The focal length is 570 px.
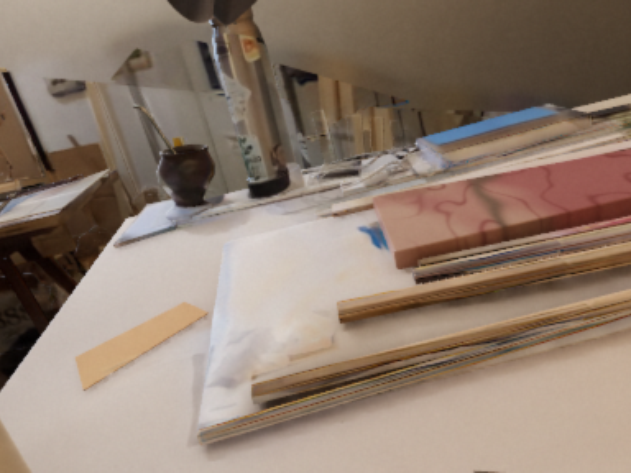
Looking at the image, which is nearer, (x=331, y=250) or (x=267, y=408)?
(x=267, y=408)

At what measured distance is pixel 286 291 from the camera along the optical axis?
0.553 metres

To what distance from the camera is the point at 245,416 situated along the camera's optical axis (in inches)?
15.99

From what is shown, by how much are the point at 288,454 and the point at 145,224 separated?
652mm

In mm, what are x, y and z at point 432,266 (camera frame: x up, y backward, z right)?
(-27, -501, 105)

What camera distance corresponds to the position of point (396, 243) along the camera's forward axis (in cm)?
53.8

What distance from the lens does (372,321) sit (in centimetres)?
46.0

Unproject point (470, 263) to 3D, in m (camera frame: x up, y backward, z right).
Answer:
(-0.024, -0.490, 0.137)

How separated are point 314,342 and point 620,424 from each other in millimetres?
226

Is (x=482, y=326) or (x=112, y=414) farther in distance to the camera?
(x=112, y=414)

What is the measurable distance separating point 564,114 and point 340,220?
1.496ft

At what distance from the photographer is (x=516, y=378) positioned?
0.387m

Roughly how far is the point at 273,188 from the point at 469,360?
56.4cm

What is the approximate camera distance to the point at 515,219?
20.82 inches

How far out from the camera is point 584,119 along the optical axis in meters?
0.856

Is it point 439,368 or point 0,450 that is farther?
point 439,368

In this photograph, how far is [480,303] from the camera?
455 mm
